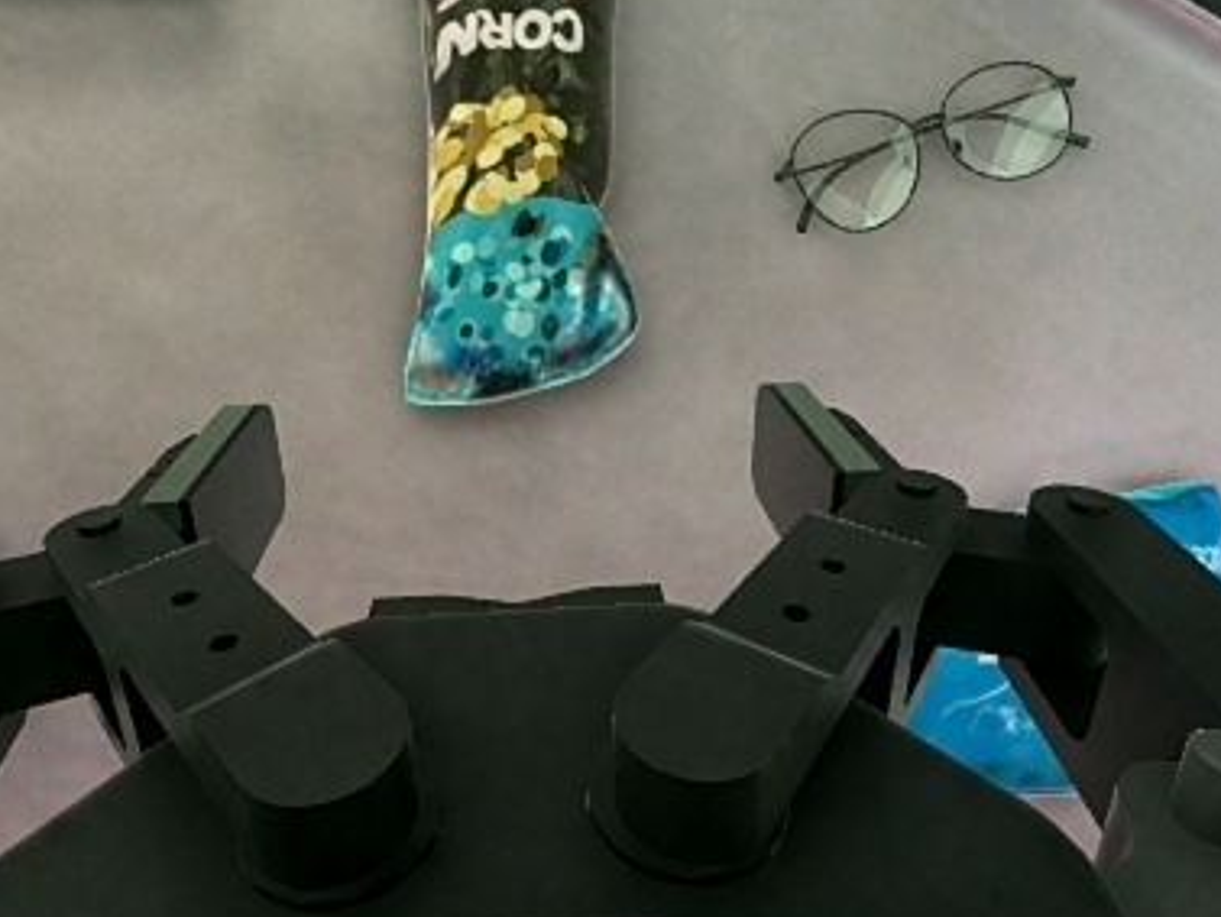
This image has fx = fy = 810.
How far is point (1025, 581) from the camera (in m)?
0.097
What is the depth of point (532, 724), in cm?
6.9
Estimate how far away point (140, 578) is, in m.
0.079
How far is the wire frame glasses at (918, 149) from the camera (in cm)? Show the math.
True size ≈ 12.1 cm
Endpoints: (800, 189), (1068, 100)
Size in the image = √((1068 − 800)² + (189 − 100)²) = 282 px
Depth = focal length × true size ÷ size in the image = 810 × 12.1 ÷ 282 = 34.8 cm
